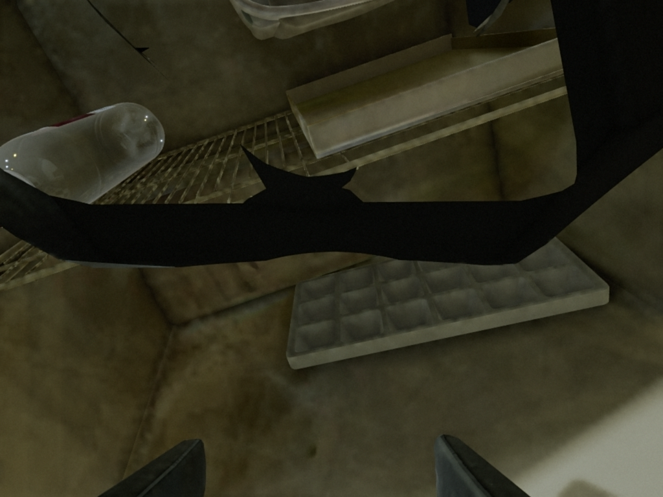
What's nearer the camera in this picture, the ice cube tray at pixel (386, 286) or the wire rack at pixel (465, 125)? the wire rack
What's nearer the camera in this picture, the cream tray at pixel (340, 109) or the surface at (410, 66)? the cream tray at pixel (340, 109)
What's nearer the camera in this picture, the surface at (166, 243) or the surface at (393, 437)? the surface at (166, 243)
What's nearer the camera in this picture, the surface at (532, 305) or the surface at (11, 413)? the surface at (11, 413)
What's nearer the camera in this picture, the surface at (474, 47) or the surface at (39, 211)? the surface at (39, 211)
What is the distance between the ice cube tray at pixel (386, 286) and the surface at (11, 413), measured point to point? 11.0 inches
